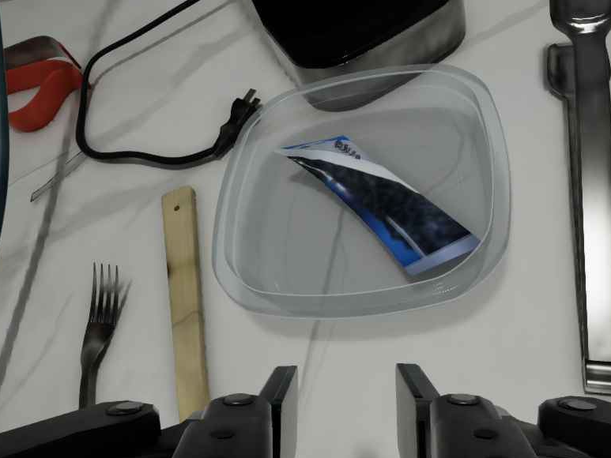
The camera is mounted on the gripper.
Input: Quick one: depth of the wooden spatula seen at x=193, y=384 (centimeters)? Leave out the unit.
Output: 30.6
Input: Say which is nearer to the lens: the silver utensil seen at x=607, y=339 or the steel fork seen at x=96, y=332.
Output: silver utensil
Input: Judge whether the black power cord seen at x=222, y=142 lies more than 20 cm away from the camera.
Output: yes
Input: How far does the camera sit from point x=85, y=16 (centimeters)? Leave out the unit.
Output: 63.1
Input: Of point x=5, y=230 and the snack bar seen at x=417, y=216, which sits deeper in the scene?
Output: point x=5, y=230
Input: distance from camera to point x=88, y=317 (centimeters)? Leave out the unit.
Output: 37.3
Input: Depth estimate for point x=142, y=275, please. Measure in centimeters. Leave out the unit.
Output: 37.7
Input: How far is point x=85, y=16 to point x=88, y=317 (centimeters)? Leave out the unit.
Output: 41.6
